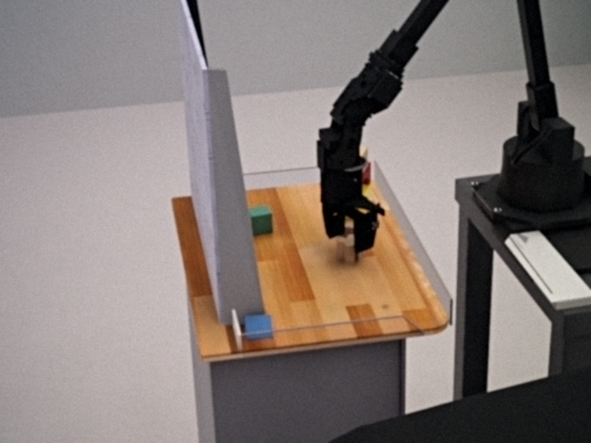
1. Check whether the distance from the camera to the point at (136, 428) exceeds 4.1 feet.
Yes
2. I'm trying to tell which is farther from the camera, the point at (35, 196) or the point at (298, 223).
point at (35, 196)
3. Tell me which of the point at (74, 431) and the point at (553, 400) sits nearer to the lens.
point at (553, 400)
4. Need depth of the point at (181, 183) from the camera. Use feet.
11.2
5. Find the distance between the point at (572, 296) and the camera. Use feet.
4.6
